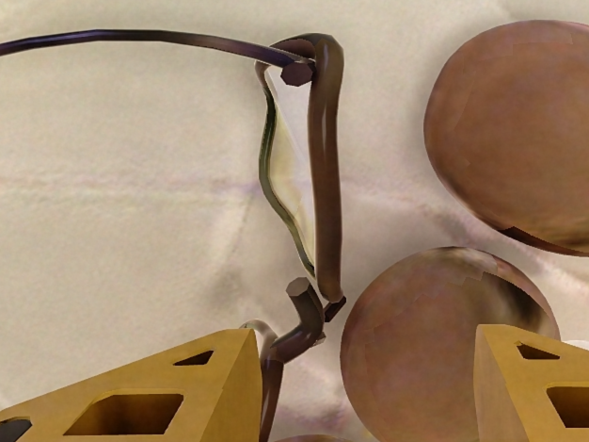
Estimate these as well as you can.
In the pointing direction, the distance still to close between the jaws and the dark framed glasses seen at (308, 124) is 5 cm.
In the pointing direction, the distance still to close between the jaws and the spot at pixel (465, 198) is 6 cm.
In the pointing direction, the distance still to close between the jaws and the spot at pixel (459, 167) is 6 cm.
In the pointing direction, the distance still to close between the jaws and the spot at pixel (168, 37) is 6 cm.
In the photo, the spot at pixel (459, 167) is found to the right of the gripper.
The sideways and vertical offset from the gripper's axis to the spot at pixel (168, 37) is 4 cm to the left and 3 cm up.
